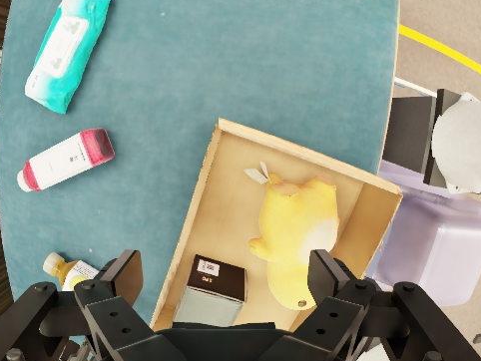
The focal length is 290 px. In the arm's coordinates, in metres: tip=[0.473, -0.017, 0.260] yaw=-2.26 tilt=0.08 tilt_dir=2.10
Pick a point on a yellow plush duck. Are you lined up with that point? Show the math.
Yellow plush duck: at (286, 204)
Spot straight below the gripper: (231, 163)
Offset right in the picture ~ 0.067 m
Offset up in the picture ~ -0.031 m
Picture right, in the arm's axes = (cos(yaw), sin(yaw)) = (cos(-2.26), sin(-2.26)) = (-0.636, -0.772)
Picture up, in the arm's axes = (-sin(yaw), cos(yaw)) = (0.772, -0.636)
Move = offset right * picture right + offset up * picture up = 0.067 * (-0.636, -0.772) + (-0.031) * (0.772, -0.636) = (-0.067, -0.032) m
New position = tip + move = (0.473, -0.017) + (-0.067, -0.032) = (0.406, -0.049) m
Distance to move = sqrt((-0.067)**2 + (-0.032)**2) = 0.074 m
Lined up (within 0.02 m)? 0.074 >= 0.02, so no
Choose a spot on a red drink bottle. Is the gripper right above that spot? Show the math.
Red drink bottle: at (50, 164)
Spot straight below the gripper: (231, 163)
Offset right in the picture ~ -0.276 m
Offset up in the picture ~ 0.015 m
Picture right, in the arm's axes = (cos(yaw), sin(yaw)) = (cos(-2.26), sin(-2.26)) = (-0.636, -0.772)
Picture up, in the arm's axes = (-sin(yaw), cos(yaw)) = (0.772, -0.636)
Move = offset right * picture right + offset up * picture up = -0.276 * (-0.636, -0.772) + 0.015 * (0.772, -0.636) = (0.187, 0.204) m
New position = tip + move = (0.473, -0.017) + (0.187, 0.204) = (0.660, 0.187) m
Distance to move = sqrt(0.187**2 + 0.204**2) = 0.277 m
Lined up (within 0.02 m)? 0.277 >= 0.02, so no
